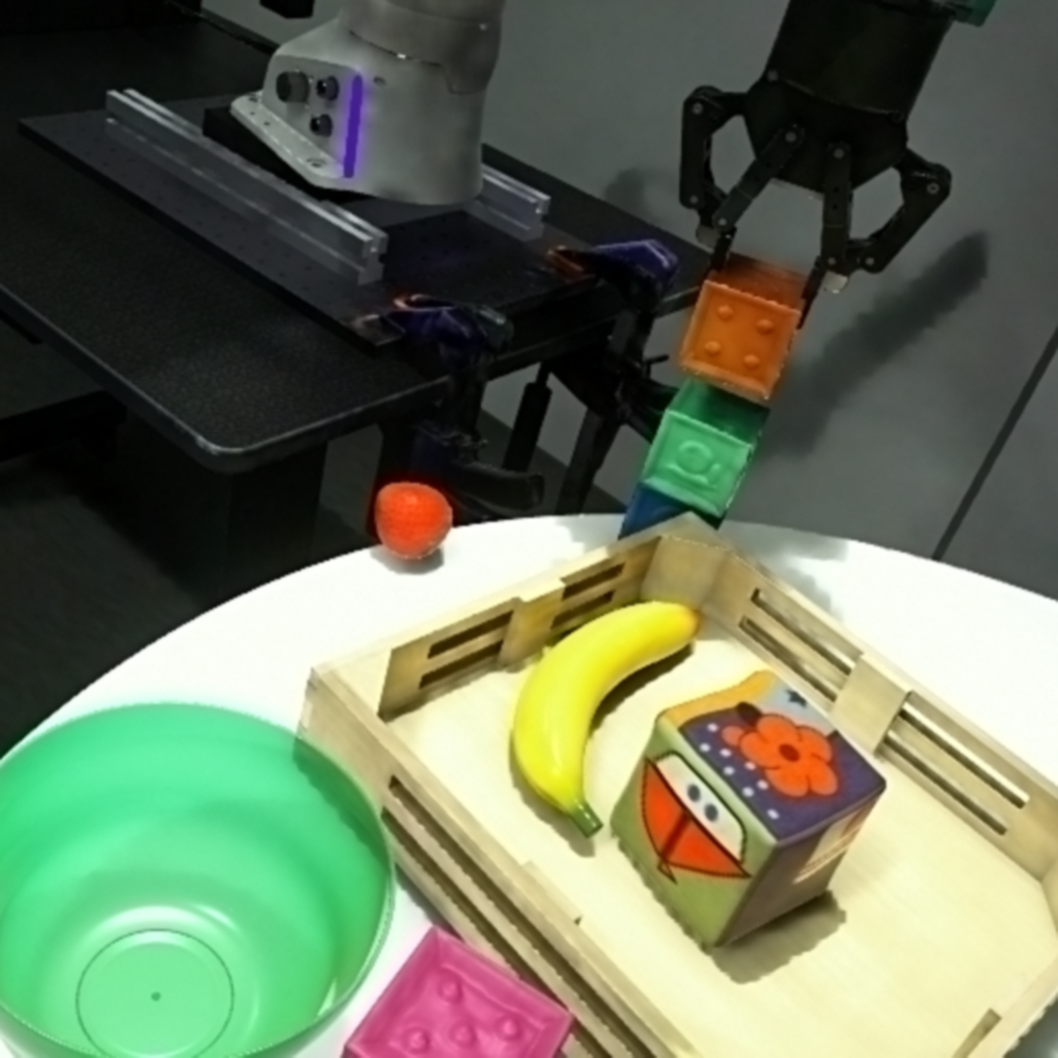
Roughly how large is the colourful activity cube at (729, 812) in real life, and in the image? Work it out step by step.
Real size ≈ 10.6 cm
Endpoints: (655, 881), (829, 722)
Size in the image = √((829 − 655)² + (881 − 722)²) = 236 px
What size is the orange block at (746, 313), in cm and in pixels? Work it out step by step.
Real size ≈ 7.4 cm
Endpoints: (723, 382), (765, 262)
Size in the image = √((765 − 723)² + (382 − 262)²) = 127 px
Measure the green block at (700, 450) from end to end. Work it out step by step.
Real size ≈ 7.4 cm
Endpoints: (679, 501), (726, 391)
Size in the image = √((726 − 679)² + (501 − 391)²) = 120 px
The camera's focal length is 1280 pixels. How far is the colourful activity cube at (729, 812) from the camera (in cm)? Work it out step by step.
Distance = focal length × real size / size in the image = 1280 × 10.6 / 236 = 57.5 cm
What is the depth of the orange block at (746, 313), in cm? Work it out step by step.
Distance = focal length × real size / size in the image = 1280 × 7.4 / 127 = 74.6 cm
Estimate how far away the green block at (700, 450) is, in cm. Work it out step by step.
Distance = focal length × real size / size in the image = 1280 × 7.4 / 120 = 78.9 cm
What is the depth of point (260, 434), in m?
0.785
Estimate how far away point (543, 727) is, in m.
0.606
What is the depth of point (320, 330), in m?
0.915
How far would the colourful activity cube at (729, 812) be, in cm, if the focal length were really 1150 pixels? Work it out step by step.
Distance = focal length × real size / size in the image = 1150 × 10.6 / 236 = 51.7 cm
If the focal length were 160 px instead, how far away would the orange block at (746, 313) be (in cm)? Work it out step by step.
Distance = focal length × real size / size in the image = 160 × 7.4 / 127 = 9.3 cm
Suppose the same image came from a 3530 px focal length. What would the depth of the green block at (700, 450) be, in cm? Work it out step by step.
Distance = focal length × real size / size in the image = 3530 × 7.4 / 120 = 217.7 cm
